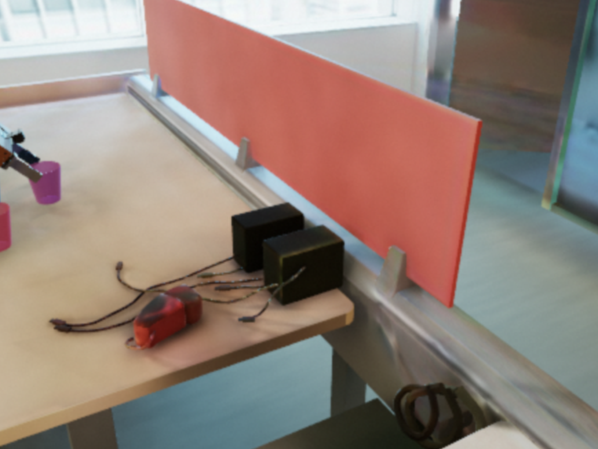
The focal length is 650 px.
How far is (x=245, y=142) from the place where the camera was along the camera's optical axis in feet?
5.038

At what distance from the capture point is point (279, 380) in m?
2.055

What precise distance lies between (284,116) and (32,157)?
1.995 ft

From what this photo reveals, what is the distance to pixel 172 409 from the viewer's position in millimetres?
1942

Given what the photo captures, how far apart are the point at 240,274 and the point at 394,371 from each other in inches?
13.24

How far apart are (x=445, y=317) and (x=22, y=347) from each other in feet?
2.204

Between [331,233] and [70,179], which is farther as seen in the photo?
[70,179]

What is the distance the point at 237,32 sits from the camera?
146.6cm

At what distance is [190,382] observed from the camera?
6.724ft

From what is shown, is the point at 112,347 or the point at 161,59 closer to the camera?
the point at 112,347

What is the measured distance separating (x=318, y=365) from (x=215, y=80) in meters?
0.995

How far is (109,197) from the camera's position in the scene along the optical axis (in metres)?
1.526

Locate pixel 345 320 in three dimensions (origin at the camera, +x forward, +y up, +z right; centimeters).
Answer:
(111.9, -16.6, 8.0)

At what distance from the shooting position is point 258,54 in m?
1.397

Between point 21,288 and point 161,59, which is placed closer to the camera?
point 21,288

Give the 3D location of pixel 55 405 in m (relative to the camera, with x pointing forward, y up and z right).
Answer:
(0.918, -0.255, -0.343)

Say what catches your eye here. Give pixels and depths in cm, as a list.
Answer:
- black power adapter (320, 251): 112.2 cm
- purple cup (50, 186): 146.7 cm

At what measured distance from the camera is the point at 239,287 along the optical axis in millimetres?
1179
